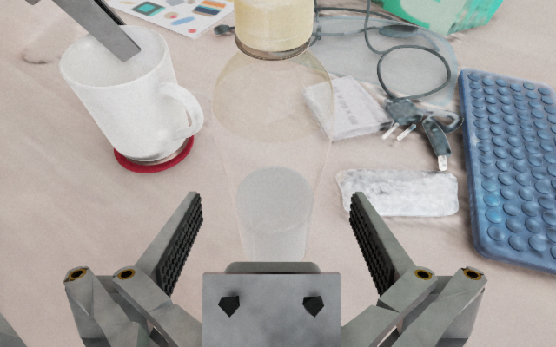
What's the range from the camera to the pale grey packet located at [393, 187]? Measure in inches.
12.6 inches
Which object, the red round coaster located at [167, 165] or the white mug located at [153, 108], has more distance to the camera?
the red round coaster
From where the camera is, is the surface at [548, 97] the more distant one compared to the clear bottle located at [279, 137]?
yes
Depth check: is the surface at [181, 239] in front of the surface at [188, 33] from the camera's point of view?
yes
